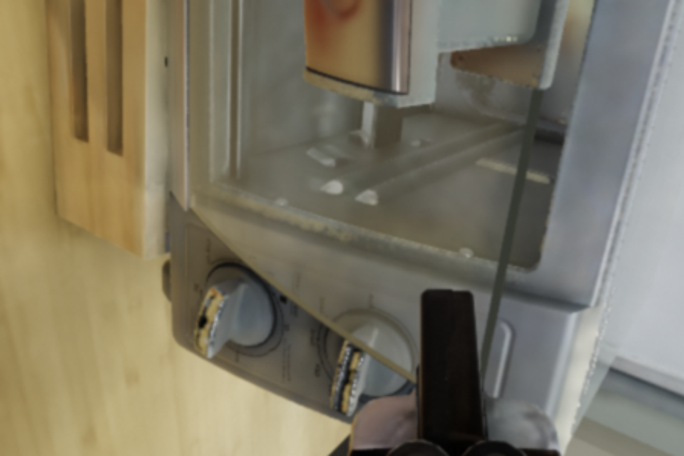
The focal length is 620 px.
The spot at x=533, y=265: nearer than 0.15 meters to the end effector's fingertips?
Answer: yep
How far to the left or right of where the gripper is pointing is the spot at x=55, y=14 (m)? Tell me briefly.
Answer: For the spot at x=55, y=14: 0.161 meters to the left.
If we only count the gripper's forward direction, how far is the spot at x=55, y=14 from the fingertips (m)? Tell me briefly.
Answer: Looks like 0.162 meters.
